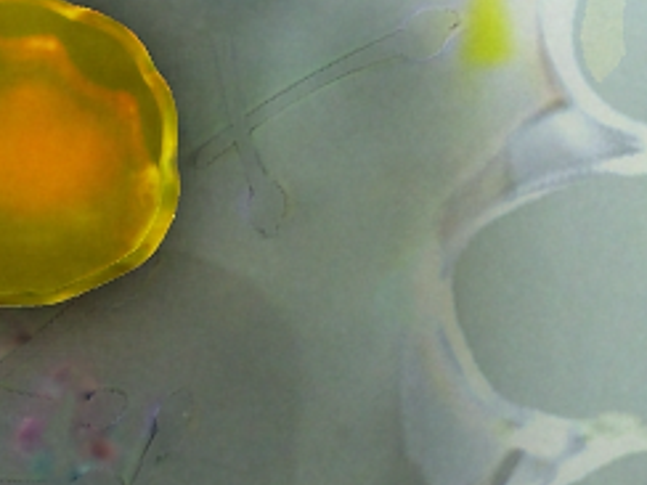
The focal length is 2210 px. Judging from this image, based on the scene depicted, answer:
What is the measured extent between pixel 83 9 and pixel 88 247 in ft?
0.139

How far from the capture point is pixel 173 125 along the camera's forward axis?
0.385 metres

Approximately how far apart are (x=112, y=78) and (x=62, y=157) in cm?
1.7

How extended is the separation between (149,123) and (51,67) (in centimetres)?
2.2

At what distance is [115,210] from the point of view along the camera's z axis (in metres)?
0.392

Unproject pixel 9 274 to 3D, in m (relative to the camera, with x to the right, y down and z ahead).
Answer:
(-0.055, 0.006, 0.389)

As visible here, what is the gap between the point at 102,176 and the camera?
396 millimetres

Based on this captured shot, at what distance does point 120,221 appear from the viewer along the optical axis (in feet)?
1.283

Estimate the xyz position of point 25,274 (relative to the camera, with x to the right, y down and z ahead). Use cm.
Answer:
(-5.3, 0.6, 38.9)

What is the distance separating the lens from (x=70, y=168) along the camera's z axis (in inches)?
15.68

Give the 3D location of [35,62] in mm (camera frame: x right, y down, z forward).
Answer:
(-52, -33, 399)

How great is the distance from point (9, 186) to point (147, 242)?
3.1 cm

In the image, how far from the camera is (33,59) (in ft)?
1.308

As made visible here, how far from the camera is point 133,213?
1.279 feet

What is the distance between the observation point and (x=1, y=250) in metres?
0.392

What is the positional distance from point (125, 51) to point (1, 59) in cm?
2.4

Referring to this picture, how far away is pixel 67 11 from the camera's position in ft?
1.284
